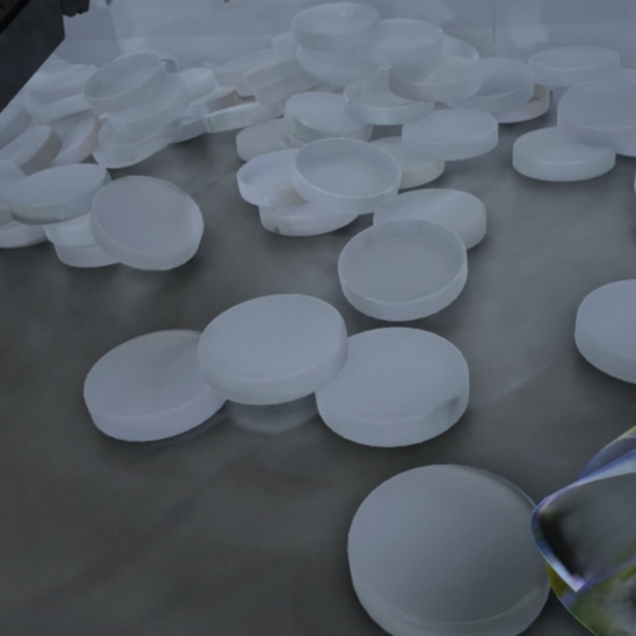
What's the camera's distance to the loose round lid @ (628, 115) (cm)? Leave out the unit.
36.8

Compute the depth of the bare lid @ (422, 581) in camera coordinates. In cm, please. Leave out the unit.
17.4

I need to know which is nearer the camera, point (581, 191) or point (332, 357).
point (332, 357)

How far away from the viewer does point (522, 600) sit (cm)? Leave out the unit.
16.6

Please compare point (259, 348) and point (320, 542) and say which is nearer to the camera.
point (320, 542)

